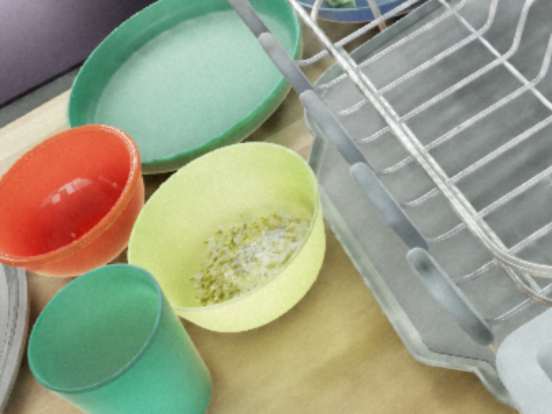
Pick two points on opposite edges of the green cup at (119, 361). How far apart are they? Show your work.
True size ≈ 6.9 cm
Edge pixels: (60, 396), (182, 326)
Size in pixels = √((182 - 60)² + (396 - 326)²) = 141 px
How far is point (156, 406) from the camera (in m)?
0.54
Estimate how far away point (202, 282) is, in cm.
63.7
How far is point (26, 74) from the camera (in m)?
2.22
